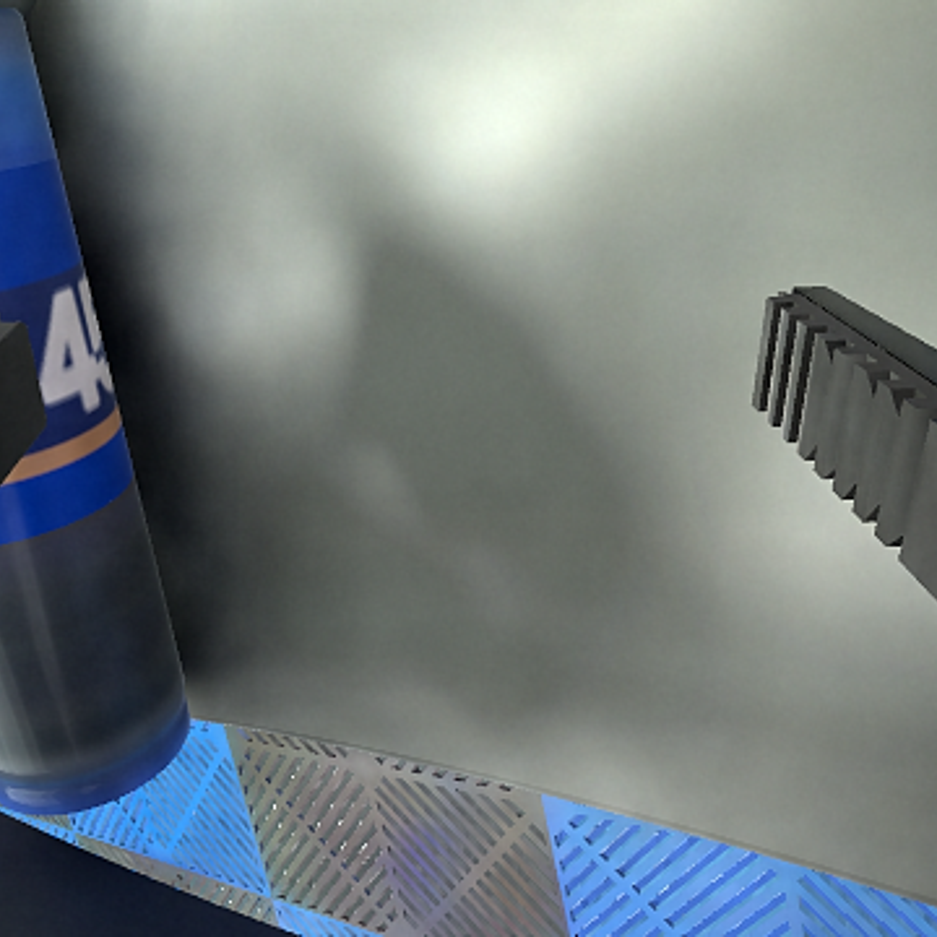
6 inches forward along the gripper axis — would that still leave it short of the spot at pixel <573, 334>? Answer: nope
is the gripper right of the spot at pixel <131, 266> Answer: yep
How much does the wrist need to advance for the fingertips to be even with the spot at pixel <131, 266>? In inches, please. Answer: 6.0 inches
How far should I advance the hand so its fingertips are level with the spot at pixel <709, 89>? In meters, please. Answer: 0.051 meters
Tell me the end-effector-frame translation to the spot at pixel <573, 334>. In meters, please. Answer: 0.033 meters right, 0.022 meters down and 0.072 meters forward
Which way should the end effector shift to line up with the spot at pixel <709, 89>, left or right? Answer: right
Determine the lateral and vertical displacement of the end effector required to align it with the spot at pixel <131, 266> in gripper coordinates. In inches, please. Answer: 2.6 inches left and 1.1 inches down
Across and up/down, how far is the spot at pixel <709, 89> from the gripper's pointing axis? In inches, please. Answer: 1.8 inches right and 0.9 inches up
